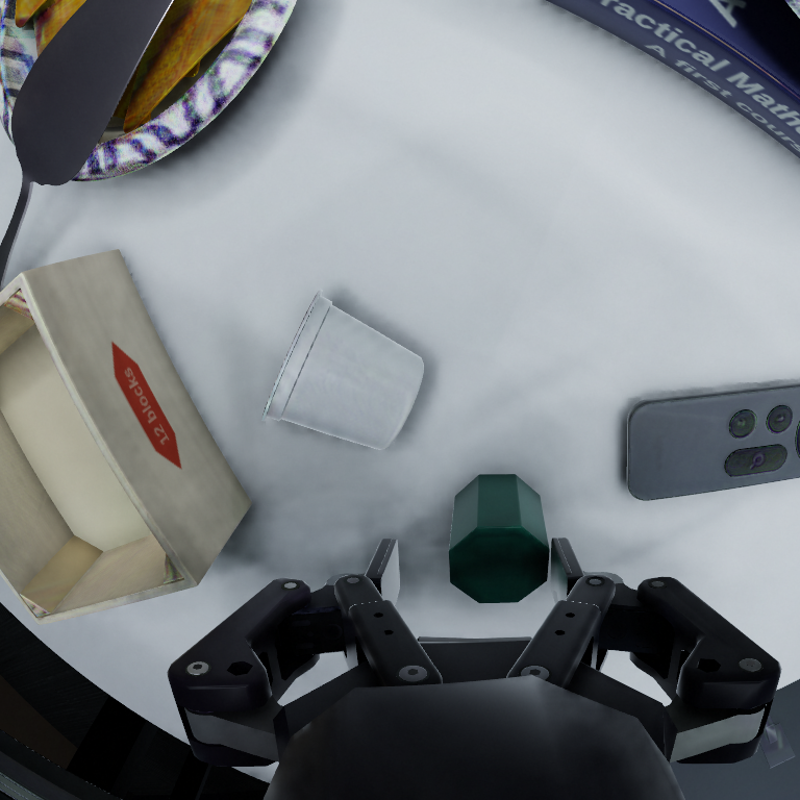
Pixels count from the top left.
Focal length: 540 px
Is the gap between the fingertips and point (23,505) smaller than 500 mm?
yes
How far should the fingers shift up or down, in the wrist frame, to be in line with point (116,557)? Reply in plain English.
Just 22 mm down.
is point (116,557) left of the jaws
yes
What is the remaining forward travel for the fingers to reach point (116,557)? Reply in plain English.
Around 21 mm forward.
